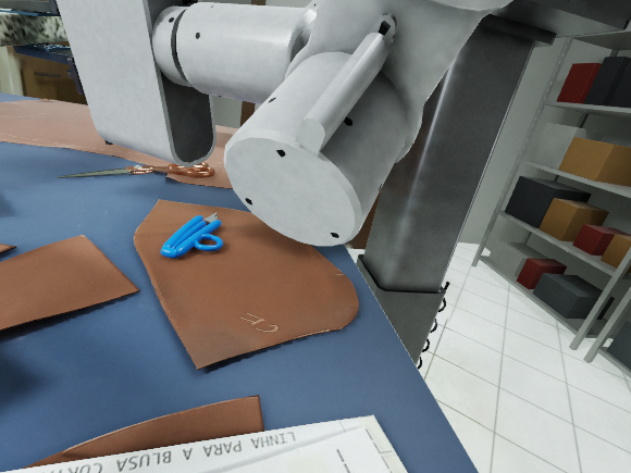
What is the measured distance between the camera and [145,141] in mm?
250

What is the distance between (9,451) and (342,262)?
299mm

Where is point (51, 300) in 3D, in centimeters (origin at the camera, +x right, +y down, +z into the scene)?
(-18.8, 4.6, 23.9)

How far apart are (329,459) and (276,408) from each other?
4.1 centimetres

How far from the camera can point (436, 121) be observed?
1.629 feet

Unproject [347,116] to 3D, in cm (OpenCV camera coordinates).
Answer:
(1.1, -4.0, 11.4)

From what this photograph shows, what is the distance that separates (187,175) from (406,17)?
0.517 m

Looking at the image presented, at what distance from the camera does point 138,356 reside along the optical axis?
0.710 ft

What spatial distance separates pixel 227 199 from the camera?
510 millimetres

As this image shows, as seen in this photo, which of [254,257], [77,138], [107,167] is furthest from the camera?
[77,138]

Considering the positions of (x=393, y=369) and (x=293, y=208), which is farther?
(x=393, y=369)

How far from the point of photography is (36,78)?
5.807 feet

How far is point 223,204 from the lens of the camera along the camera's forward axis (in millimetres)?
486

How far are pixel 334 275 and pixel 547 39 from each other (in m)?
0.440

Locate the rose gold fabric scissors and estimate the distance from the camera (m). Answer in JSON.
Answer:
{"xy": [195, 171], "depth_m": 0.590}

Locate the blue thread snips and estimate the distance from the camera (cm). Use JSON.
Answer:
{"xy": [172, 246], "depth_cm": 33.1}

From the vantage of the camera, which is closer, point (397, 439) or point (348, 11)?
point (348, 11)

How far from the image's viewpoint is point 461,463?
0.191m

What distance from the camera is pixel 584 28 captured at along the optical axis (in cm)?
42.0
